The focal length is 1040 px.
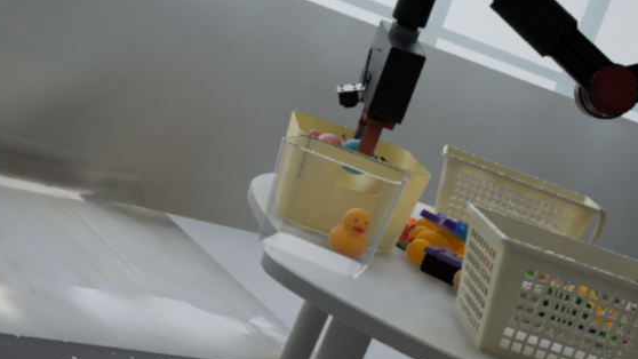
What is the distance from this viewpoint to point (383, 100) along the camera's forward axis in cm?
123.2

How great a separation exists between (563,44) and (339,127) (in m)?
0.310

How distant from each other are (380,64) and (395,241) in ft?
0.706

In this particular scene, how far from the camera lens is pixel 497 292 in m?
0.903

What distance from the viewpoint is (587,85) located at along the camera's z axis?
1.245 meters

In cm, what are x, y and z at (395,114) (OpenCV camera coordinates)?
(9.0, -7.7, 123.9)

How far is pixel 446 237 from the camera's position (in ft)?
4.104

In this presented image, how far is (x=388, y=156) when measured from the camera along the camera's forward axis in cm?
138.2

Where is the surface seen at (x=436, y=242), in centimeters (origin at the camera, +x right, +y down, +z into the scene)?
(13.7, 7.4, 121.5)

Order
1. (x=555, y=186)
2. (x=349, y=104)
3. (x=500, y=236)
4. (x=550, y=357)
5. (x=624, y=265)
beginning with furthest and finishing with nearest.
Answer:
1. (x=555, y=186)
2. (x=349, y=104)
3. (x=624, y=265)
4. (x=550, y=357)
5. (x=500, y=236)

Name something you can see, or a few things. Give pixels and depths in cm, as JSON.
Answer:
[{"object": "clear plastic box", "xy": [335, 191], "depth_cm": 99.1}]

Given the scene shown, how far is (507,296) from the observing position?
90.4 cm

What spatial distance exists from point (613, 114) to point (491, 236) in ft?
1.259

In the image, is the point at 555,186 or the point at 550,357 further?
the point at 555,186

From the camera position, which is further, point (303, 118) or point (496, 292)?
point (303, 118)

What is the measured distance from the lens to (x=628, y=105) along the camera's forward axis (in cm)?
124.1

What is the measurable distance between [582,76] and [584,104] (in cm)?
5.7

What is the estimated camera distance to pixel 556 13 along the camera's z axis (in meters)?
1.229
